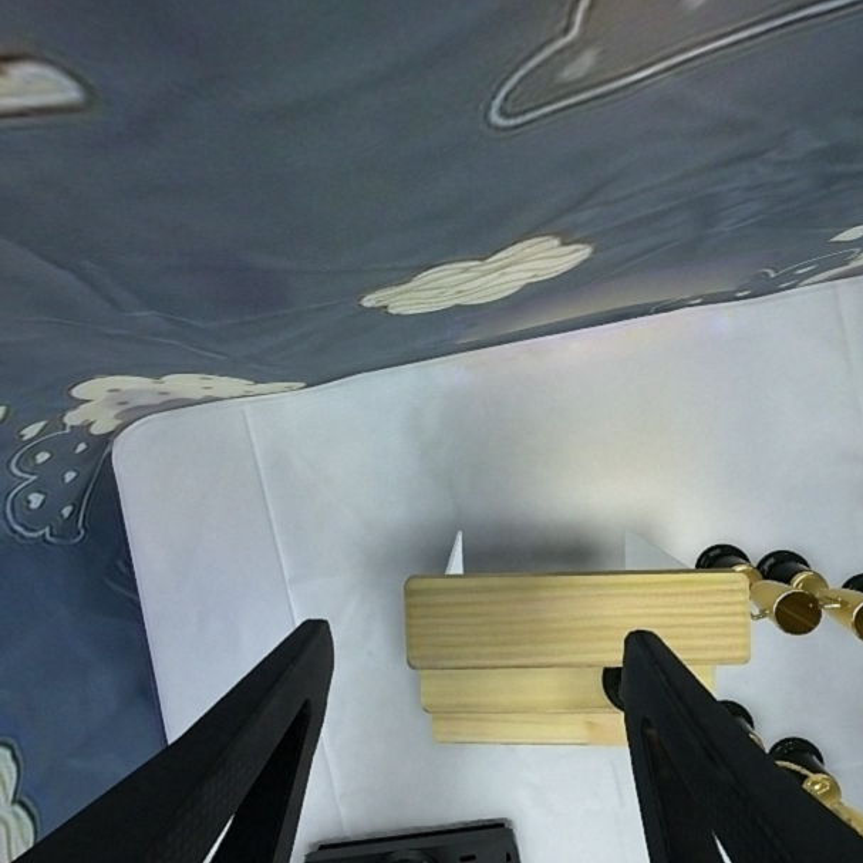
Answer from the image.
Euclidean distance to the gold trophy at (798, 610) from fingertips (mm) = 332
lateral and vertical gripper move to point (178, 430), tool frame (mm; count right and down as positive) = [-286, 111]
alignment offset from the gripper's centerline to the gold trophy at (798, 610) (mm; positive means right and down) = [230, 171]
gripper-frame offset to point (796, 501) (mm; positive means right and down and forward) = [278, 147, 268]
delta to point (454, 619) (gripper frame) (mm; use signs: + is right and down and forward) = [-11, 136, 117]
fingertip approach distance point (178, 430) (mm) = 301
